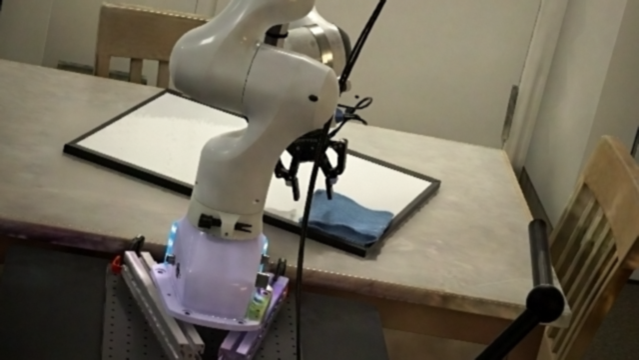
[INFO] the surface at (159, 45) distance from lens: 3.95 m
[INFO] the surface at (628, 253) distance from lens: 3.43 m
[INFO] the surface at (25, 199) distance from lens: 3.27 m
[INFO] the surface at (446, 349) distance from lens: 3.80 m
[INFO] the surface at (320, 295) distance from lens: 3.23 m
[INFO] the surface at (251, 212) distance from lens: 2.92 m
